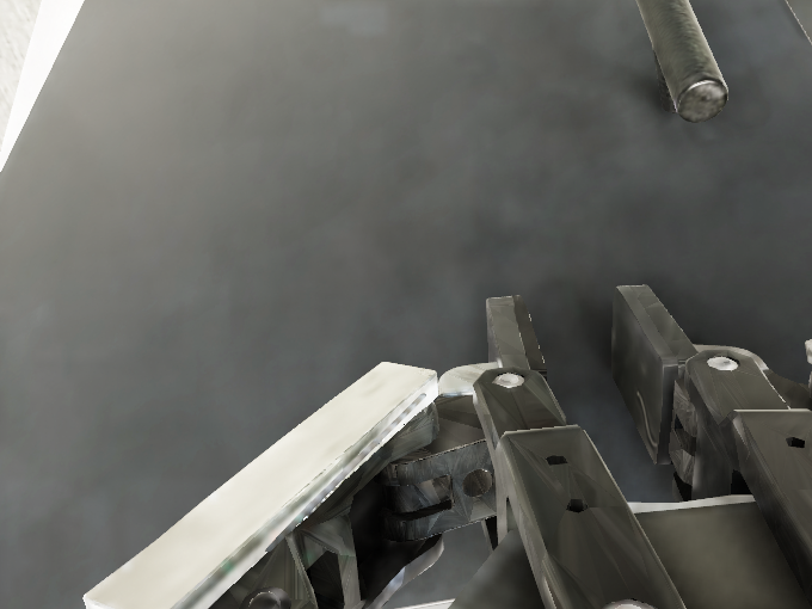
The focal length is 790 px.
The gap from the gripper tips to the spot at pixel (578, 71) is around 11.3 cm.
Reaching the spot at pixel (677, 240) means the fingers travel 3.1 cm right, 1.1 cm up and 2.8 cm forward.
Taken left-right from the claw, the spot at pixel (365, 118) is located 4.9 cm left.
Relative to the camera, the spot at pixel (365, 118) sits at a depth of 27.0 cm.
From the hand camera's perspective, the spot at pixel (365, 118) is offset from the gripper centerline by 2.6 cm up.
